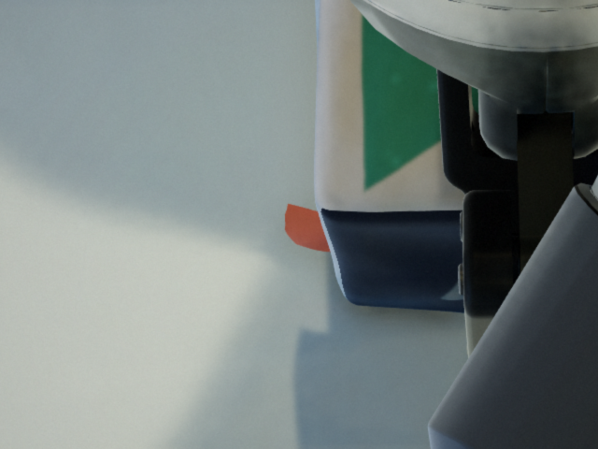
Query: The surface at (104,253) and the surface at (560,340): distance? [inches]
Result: 14.8 inches
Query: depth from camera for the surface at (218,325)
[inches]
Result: 23.9 inches
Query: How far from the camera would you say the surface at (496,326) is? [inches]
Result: 10.2 inches
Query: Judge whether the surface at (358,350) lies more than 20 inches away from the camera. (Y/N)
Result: Y
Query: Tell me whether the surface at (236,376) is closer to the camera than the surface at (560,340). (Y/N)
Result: N
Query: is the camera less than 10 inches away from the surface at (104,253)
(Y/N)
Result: N
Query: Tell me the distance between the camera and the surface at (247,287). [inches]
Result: 23.9 inches
